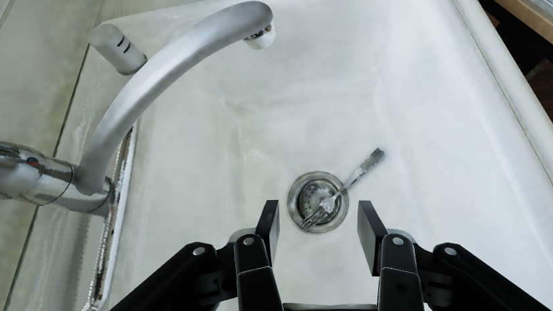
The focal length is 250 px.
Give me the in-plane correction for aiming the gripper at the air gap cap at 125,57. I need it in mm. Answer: Left by 255 mm, up by 110 mm.
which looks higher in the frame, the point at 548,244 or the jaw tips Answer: The jaw tips.
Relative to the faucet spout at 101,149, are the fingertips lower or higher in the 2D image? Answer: Lower.
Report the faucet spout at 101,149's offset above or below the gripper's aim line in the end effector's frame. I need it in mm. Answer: Up by 23 mm.
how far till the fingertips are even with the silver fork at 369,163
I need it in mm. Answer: 305 mm.
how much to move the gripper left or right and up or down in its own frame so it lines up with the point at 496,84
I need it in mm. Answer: Right by 210 mm, up by 74 mm.
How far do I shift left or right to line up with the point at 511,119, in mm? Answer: Right by 209 mm.
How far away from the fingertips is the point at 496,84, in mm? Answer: 271 mm.
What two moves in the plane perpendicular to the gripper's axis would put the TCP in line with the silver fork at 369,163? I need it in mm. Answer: Right by 114 mm, down by 69 mm.
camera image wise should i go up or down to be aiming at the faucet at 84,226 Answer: Down.
